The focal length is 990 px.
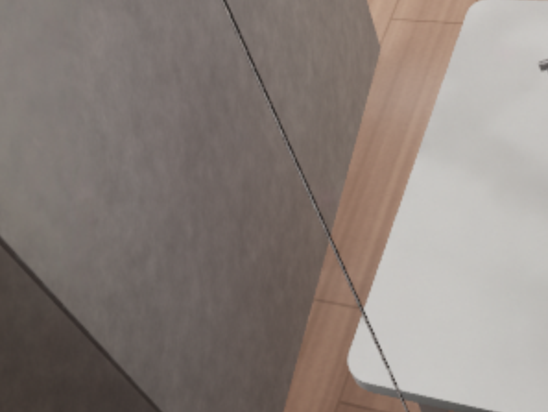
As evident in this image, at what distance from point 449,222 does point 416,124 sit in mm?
1089

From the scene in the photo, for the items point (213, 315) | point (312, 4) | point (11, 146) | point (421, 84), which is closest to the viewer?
point (11, 146)

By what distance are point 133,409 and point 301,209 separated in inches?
26.86

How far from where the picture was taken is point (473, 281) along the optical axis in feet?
3.67

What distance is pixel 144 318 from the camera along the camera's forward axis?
4.582 ft

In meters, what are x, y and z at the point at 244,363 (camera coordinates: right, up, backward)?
(-0.051, -0.274, -1.733)

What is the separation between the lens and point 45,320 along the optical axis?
46.28 inches

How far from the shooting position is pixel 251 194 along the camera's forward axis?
5.649 ft

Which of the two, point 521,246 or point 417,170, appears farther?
point 417,170

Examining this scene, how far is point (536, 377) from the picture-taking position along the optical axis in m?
1.03

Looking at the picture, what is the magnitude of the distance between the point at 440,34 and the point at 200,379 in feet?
3.88

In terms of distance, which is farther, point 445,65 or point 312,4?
point 445,65

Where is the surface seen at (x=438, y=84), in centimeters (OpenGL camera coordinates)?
(38.3, 28.4, -228.8)

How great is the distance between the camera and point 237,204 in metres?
1.67

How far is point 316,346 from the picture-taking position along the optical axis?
6.508 ft

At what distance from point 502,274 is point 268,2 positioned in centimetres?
81.2

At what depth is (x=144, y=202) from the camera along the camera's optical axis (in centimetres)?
137.8

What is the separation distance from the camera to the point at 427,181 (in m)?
1.22

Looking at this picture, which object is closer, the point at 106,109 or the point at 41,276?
the point at 41,276

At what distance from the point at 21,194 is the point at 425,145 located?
0.50 m

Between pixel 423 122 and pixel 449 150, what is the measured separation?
3.325 ft

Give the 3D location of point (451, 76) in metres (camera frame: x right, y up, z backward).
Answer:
(0.236, 0.172, -1.304)

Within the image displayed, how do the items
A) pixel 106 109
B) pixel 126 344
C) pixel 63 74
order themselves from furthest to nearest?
pixel 126 344 > pixel 106 109 > pixel 63 74
